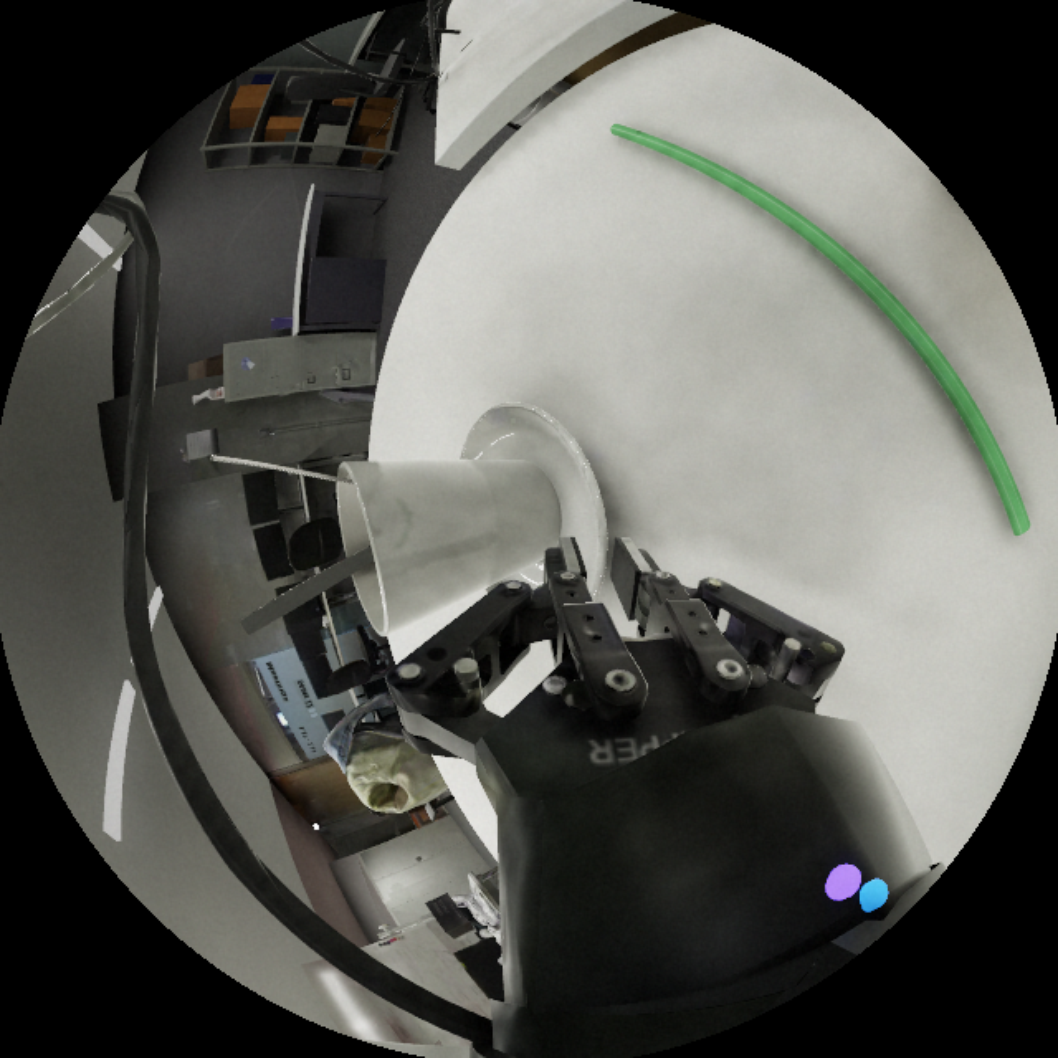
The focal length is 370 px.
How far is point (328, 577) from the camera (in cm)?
19.4
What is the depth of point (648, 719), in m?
0.068
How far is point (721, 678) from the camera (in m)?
0.067
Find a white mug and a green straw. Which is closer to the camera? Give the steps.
White mug: at (506, 521), depth ≈ 17.9 cm
Green straw: at (736, 184), depth ≈ 8.4 cm
Compare the depths: 8.4 < 17.9
Closer to the camera: green straw
